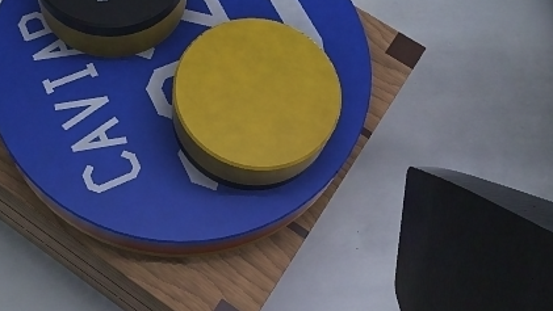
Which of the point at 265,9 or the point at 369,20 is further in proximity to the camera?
the point at 369,20

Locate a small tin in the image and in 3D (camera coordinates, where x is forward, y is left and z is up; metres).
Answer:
(258, 133), at (0.193, 0.005, 0.006)

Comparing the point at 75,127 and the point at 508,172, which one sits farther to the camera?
the point at 508,172

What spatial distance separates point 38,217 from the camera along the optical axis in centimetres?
22.0

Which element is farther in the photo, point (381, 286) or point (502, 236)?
point (381, 286)

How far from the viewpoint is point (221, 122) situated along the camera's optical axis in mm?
192

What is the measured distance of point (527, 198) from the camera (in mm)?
77

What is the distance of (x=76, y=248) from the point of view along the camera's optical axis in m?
0.227

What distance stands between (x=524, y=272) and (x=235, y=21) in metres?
0.150

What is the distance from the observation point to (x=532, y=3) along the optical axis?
0.399 metres

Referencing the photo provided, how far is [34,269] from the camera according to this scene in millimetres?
300

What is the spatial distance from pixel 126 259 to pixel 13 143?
51 millimetres

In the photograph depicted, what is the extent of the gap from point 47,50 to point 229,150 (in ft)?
0.241

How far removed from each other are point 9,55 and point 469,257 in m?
0.175

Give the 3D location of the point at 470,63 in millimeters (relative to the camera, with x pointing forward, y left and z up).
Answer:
(378, -105, 50)

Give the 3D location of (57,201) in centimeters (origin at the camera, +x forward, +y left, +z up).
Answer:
(19.6, 6.5, -1.4)

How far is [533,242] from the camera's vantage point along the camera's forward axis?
67 millimetres

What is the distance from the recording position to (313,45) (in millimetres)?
206
